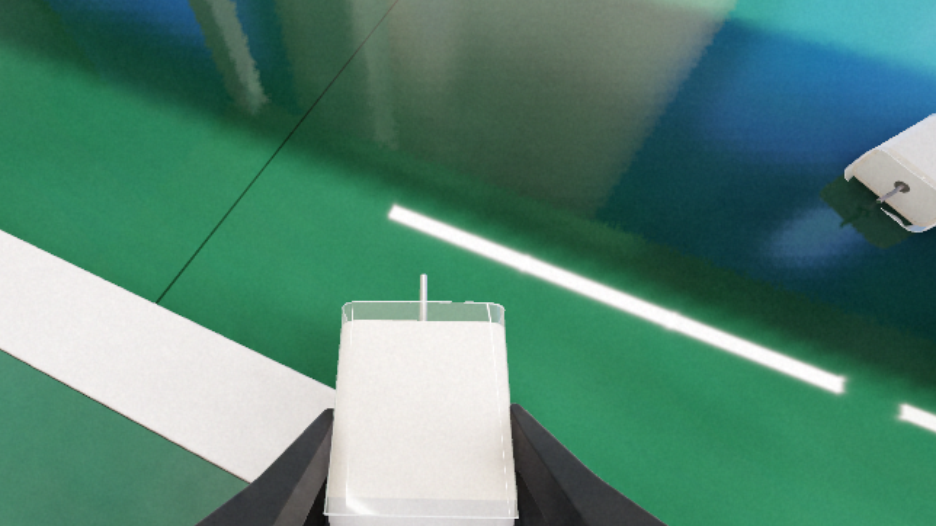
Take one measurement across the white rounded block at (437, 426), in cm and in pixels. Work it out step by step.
Physical size ~ 3.9 cm
Endpoints: (333, 434), (509, 421)
Size in the image = sqrt((509 - 333)**2 + (434 - 421)**2) = 176 px
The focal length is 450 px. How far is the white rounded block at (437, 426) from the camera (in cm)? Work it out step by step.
Depth = focal length * physical size / size in the image = 450 * 3.9 / 176 = 10.0 cm
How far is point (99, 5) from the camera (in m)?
0.28
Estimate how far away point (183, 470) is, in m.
0.16
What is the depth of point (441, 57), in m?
0.26
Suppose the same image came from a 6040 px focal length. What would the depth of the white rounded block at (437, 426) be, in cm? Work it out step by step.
Depth = focal length * physical size / size in the image = 6040 * 3.9 / 176 = 133.8 cm
